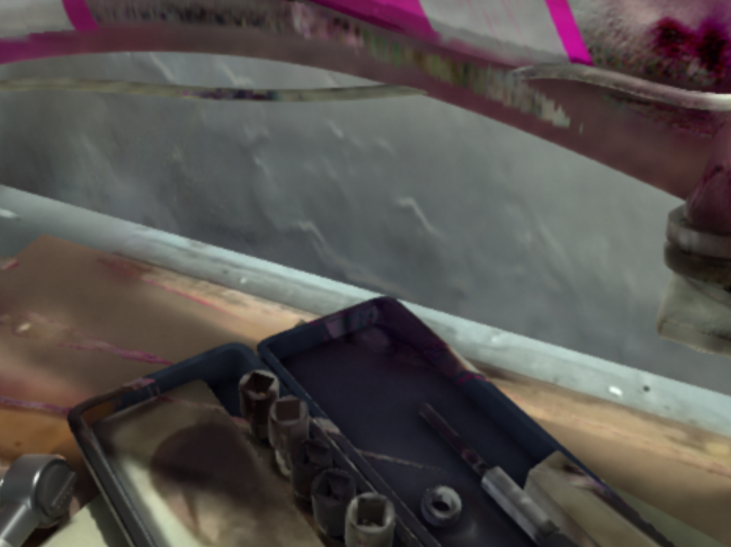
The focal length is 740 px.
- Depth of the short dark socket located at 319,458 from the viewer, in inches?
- 14.7 in
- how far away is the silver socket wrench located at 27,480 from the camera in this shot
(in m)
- 0.353 m
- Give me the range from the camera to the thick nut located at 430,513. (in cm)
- 36.5 cm
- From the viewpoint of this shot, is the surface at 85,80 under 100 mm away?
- No
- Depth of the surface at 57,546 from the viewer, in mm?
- 358 mm
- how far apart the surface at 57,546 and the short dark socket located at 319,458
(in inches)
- 5.2 in
